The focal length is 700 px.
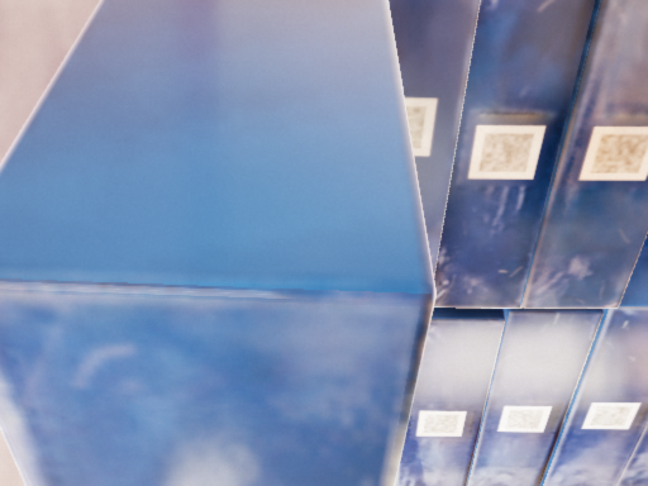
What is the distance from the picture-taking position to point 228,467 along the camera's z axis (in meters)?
0.047

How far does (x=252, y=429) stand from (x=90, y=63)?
3.0 centimetres

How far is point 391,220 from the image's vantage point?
1.60 inches

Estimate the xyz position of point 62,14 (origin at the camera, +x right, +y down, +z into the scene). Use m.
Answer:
(-0.079, -0.069, 0.211)

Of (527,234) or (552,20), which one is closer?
(552,20)

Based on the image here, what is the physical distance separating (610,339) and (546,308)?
0.026 m

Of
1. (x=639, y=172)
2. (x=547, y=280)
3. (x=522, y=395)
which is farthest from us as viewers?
(x=522, y=395)

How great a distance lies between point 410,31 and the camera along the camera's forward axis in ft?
0.453

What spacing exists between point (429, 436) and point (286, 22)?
19.7 cm

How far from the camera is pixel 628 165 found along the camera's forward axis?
157mm

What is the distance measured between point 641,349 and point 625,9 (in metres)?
0.107

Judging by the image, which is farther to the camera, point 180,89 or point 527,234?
point 527,234

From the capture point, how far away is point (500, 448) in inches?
9.36

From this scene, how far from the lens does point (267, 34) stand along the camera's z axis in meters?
0.058

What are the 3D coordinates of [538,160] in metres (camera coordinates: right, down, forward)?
(0.049, -0.019, 0.159)

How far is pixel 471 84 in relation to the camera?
0.147 m

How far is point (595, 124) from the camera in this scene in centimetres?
15.1
